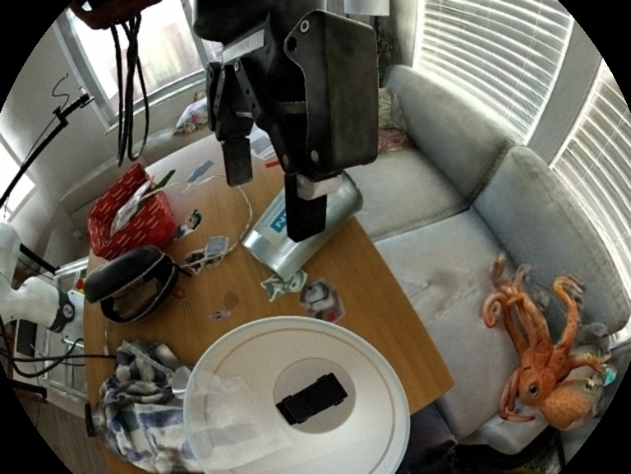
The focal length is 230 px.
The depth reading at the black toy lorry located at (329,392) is 178 mm.
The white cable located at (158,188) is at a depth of 240 mm.
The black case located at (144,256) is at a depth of 214 mm.
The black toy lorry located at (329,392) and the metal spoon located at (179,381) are 164 mm apart.
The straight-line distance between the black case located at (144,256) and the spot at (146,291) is 53 mm.
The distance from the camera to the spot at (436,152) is 1044 mm.
